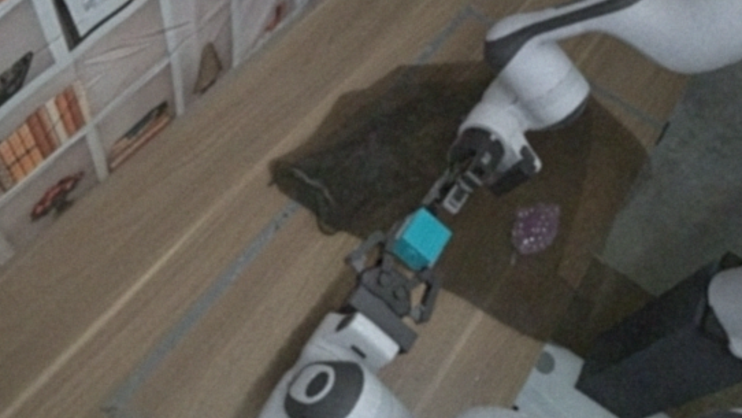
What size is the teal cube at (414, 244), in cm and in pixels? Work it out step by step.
Physical size: about 7.5 cm
Edges: (402, 259), (436, 219)
Size in the image = sqrt((436 - 402)^2 + (259 - 219)^2) = 52 px
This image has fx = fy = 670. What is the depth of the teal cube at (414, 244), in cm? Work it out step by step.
Depth = focal length * physical size / size in the image = 670 * 7.5 / 52 = 96.6 cm
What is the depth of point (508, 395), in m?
1.021
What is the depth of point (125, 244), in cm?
106.2
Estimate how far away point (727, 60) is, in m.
0.791
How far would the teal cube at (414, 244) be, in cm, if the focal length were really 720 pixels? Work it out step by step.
Depth = focal length * physical size / size in the image = 720 * 7.5 / 52 = 103.8 cm
